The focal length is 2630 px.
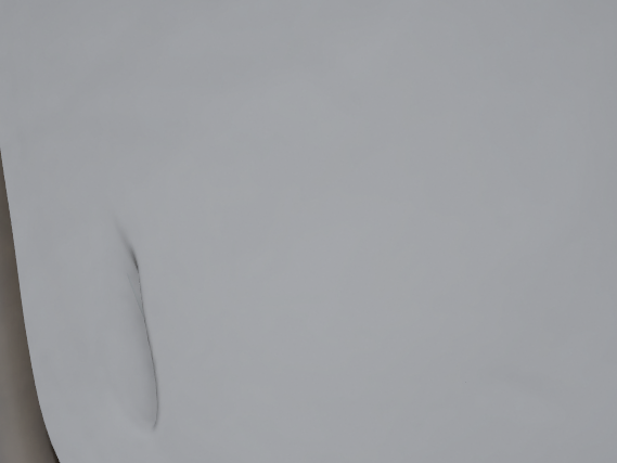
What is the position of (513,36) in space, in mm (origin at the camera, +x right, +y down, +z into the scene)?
(37, -35, 475)

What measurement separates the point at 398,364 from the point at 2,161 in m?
0.078

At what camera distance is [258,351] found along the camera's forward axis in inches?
17.25

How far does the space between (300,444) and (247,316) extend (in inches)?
1.00

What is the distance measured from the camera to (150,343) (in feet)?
1.439

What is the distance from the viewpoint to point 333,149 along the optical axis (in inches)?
18.11

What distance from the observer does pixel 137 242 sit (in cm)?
44.9

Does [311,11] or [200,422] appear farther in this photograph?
[311,11]

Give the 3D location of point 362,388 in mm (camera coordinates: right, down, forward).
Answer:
(9, 26, 436)

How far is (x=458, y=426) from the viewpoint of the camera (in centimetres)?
43.3

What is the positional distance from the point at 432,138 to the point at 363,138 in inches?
0.47

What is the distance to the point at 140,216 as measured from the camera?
0.451 meters

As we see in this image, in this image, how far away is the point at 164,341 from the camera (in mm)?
438

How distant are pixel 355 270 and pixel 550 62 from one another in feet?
0.187

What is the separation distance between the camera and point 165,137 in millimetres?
460

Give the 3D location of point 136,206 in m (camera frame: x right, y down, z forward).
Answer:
(-0.030, -0.004, 0.452)

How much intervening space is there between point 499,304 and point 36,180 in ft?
0.271

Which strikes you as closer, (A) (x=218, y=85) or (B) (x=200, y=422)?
(B) (x=200, y=422)

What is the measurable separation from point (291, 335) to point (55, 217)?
4.6 centimetres

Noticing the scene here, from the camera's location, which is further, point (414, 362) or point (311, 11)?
point (311, 11)

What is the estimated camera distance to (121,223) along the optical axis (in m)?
0.450
